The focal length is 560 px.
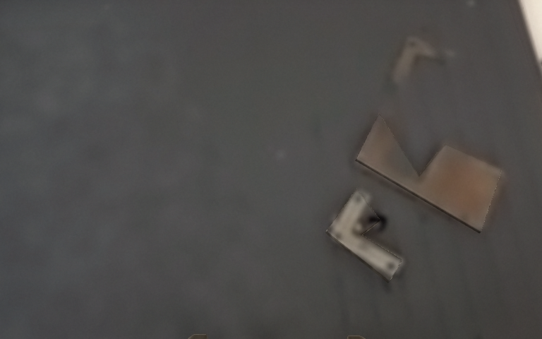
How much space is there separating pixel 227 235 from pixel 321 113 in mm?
45

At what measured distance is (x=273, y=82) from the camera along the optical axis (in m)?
0.165

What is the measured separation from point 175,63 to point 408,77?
2.75 inches

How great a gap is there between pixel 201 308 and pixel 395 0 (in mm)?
111

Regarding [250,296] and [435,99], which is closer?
[250,296]

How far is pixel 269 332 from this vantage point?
140 millimetres

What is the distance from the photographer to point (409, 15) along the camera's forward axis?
0.571 ft

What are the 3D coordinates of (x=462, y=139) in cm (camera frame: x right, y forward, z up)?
(5.5, 15.9, 0.9)

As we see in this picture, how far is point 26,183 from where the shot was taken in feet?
0.505

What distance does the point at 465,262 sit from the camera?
147 millimetres

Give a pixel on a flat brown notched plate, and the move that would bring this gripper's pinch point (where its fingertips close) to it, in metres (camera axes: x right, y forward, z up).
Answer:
[463, 183], offset (0.052, 0.045, 0.033)

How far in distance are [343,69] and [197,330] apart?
3.36 inches

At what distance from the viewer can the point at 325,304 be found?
0.143m

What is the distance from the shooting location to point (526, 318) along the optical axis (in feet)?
0.466

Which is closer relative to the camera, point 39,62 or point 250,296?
point 250,296

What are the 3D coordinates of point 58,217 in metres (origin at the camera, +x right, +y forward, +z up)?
(-0.057, 0.151, -0.013)

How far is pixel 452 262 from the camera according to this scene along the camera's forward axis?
147mm
